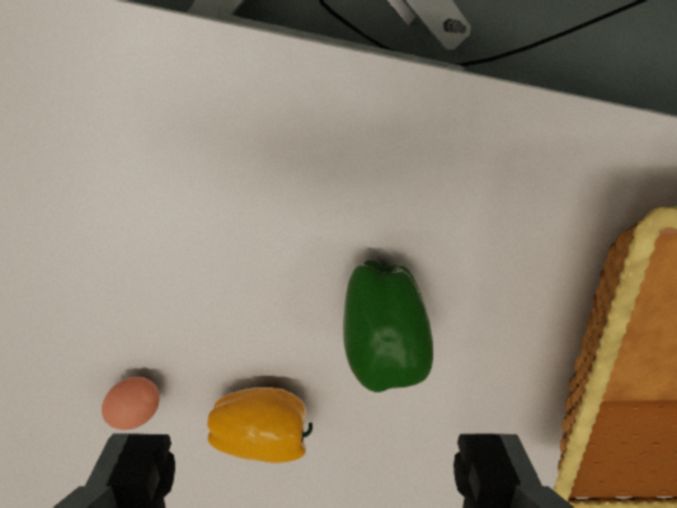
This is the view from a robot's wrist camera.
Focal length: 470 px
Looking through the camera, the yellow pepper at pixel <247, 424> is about 0.455 meters away.
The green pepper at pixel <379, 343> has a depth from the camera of 0.386 meters.
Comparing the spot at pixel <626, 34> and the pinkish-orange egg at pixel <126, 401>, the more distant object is the spot at pixel <626, 34>.
